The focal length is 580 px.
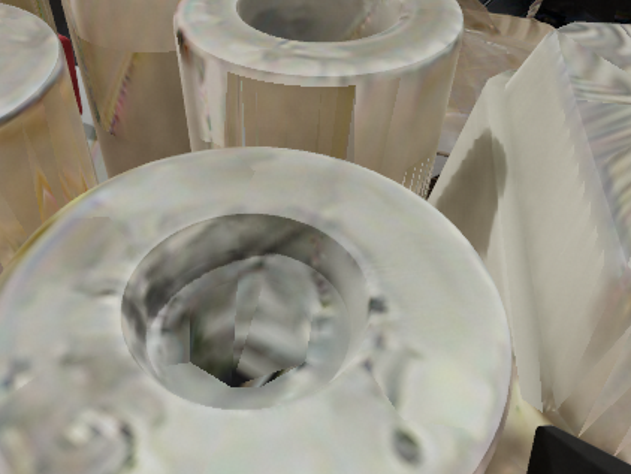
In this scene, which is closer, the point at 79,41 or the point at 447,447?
the point at 447,447

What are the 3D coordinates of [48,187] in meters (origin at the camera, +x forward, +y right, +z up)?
(0.161, -0.075, 0.014)

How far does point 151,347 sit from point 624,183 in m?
0.113

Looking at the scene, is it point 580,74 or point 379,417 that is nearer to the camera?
point 379,417

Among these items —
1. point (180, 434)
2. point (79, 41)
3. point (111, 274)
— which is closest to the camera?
point (180, 434)

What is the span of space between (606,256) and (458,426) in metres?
0.063

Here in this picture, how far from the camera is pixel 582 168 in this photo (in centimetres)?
14.7

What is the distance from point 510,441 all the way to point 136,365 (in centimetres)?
9.2

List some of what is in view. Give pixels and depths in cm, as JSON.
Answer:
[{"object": "white tightly wound roll", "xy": [323, 280], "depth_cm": 11.5}]

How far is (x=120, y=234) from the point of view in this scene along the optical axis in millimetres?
109

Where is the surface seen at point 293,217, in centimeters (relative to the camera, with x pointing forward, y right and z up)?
(11.6, -0.4, 0.4)

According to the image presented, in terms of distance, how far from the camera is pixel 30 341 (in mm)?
90

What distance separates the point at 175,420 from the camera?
8.2 centimetres

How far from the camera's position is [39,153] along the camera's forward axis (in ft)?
0.504

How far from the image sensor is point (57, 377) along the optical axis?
0.086 metres

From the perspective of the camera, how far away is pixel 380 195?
0.121 meters

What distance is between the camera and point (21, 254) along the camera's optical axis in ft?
0.343

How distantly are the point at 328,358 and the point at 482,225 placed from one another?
4.29 inches
